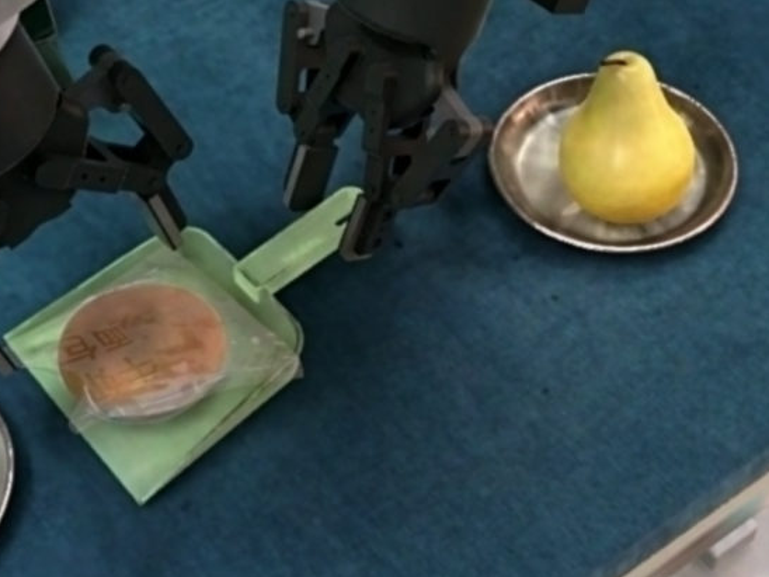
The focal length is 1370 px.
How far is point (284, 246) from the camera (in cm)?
70.7
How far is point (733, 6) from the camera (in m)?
0.88
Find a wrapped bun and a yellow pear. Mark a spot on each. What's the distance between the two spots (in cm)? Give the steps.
Wrapped bun: pixel (188, 350), depth ≈ 62.5 cm
Yellow pear: pixel (632, 167), depth ≈ 70.8 cm
Gap across the image ≈ 22.8 cm
Depth gap = 70.8 − 62.5 = 8.3 cm
Straight-line distance = √(gap across the image² + depth gap²) = √(22.8² + 8.3²) = 24.3 cm
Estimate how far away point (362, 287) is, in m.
0.72
